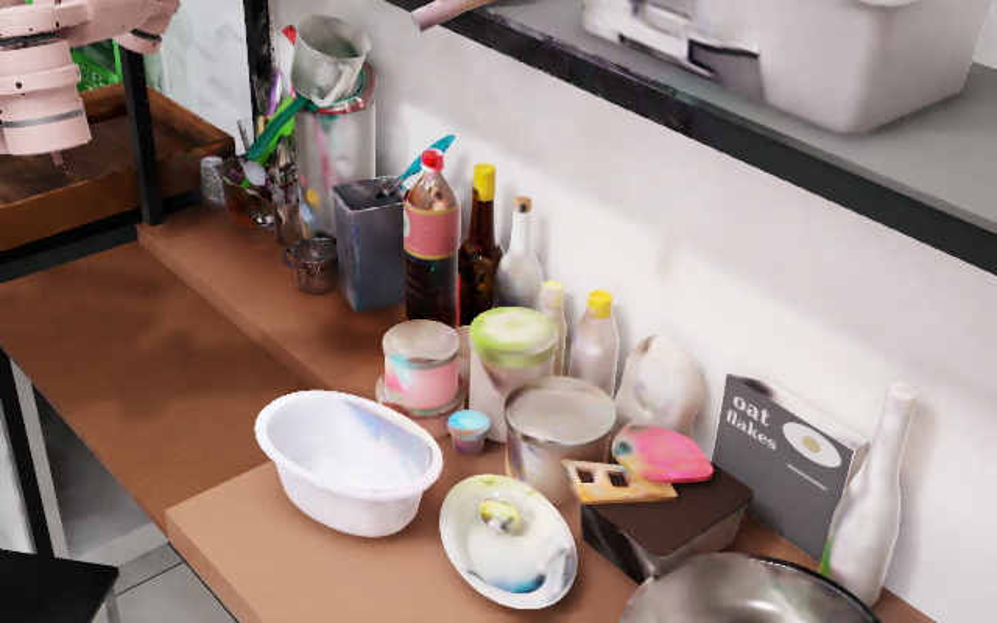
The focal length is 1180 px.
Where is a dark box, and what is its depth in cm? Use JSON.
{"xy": [606, 542], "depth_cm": 135.4}
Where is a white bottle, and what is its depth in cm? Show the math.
Position in the image: (860, 522)
Edges: (843, 496), (900, 513)
Span in the image = sqrt((900 - 843)^2 + (513 - 496)^2) = 59 px
True span ≈ 6.1 cm
Depth = focal length * true span / span in the image = 1180 * 6.1 / 59 = 122.0 cm
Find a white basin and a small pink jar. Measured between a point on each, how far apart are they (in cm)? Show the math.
White basin: at (369, 483), depth ≈ 146.5 cm
Small pink jar: at (426, 396), depth ≈ 151.0 cm
Offset across the image ≈ 12.5 cm
Depth offset = 151.0 - 146.5 = 4.5 cm
Straight-line distance = sqrt(offset across the image^2 + depth offset^2) = sqrt(12.5^2 + 4.5^2) = 13.3 cm
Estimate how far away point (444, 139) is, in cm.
166.5
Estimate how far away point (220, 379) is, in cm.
169.5
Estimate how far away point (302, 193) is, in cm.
183.3
